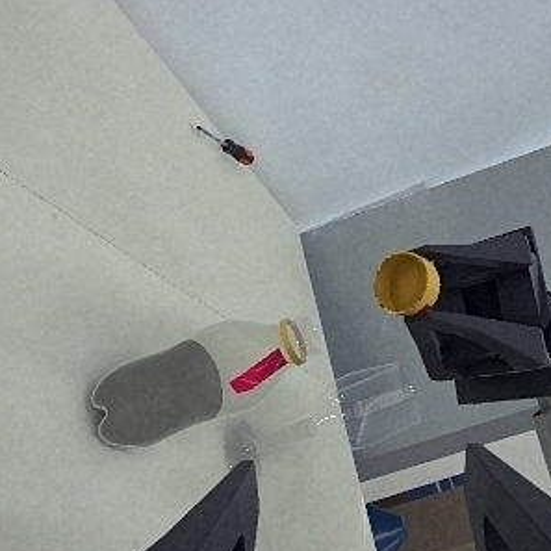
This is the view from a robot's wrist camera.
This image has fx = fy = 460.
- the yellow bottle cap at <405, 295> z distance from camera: 23 cm.
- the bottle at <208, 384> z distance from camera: 28 cm.
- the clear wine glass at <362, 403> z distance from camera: 40 cm.
